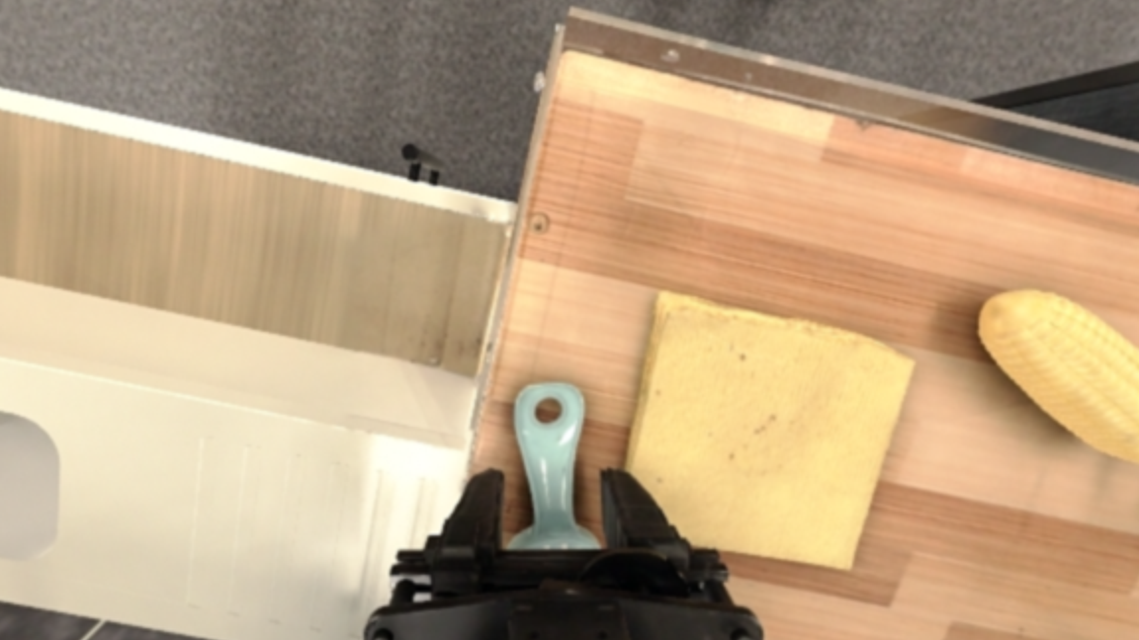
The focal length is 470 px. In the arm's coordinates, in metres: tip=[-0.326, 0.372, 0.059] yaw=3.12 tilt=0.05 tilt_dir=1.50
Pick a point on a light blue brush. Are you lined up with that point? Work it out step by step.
Light blue brush: at (552, 506)
Going straight down, the gripper lands at: (549, 475)
Gap right in the picture ≈ 0.001 m
Gap up in the picture ≈ -0.010 m
Picture right, in the arm's axes = (cos(yaw), sin(yaw)) = (cos(3.12), sin(3.12)) = (-1.000, 0.022)
Picture up, in the arm's axes = (-sin(yaw), cos(yaw)) = (-0.022, -1.000)
Move = gap right × picture right + gap up × picture up = 0.001 × (-1.000, 0.022) + (-0.010) × (-0.022, -1.000) = (-0.001, 0.010) m
New position = tip + move = (-0.326, 0.372) + (-0.001, 0.010) = (-0.327, 0.382) m
Distance to move = √((-0.001)² + 0.010²) = 0.010 m
Lined up (within 0.02 m)? 0.010 < 0.02, so yes
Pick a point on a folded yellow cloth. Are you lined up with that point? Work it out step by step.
Folded yellow cloth: at (778, 429)
Going straight down, the gripper lands at: (549, 475)
Gap right in the picture ≈ 0.095 m
Gap up in the picture ≈ 0.021 m
Picture right, in the arm's axes = (cos(yaw), sin(yaw)) = (cos(3.12), sin(3.12)) = (-1.000, 0.022)
Picture up, in the arm's axes = (-sin(yaw), cos(yaw)) = (-0.022, -1.000)
Move = gap right × picture right + gap up × picture up = 0.095 × (-1.000, 0.022) + 0.021 × (-0.022, -1.000) = (-0.095, -0.019) m
New position = tip + move = (-0.326, 0.372) + (-0.095, -0.019) = (-0.421, 0.353) m
Distance to move = √((-0.095)² + (-0.019)²) = 0.097 m
Lined up (within 0.02 m)? 0.097 ≥ 0.02, so no
